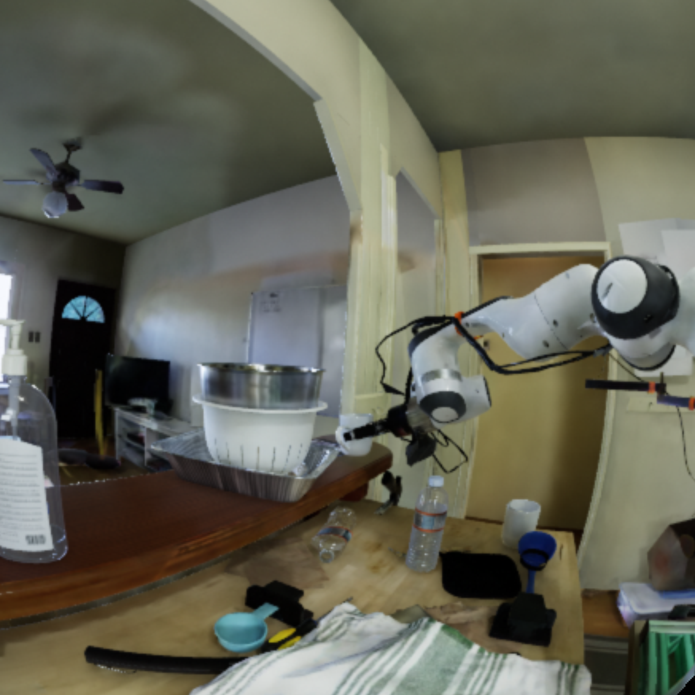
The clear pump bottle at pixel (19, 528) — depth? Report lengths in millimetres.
218 millimeters.
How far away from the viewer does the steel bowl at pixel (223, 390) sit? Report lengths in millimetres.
572 millimeters.
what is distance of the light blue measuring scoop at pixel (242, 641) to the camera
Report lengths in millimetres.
365 millimeters.
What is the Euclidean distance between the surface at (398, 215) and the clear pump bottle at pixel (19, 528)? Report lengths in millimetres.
2466 millimeters.
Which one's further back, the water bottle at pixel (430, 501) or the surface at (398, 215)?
The surface at (398, 215).
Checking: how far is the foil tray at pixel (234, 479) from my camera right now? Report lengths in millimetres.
566 millimeters.
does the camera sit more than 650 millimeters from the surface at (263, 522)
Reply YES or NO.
NO.
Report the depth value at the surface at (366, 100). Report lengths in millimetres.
1212 millimeters.
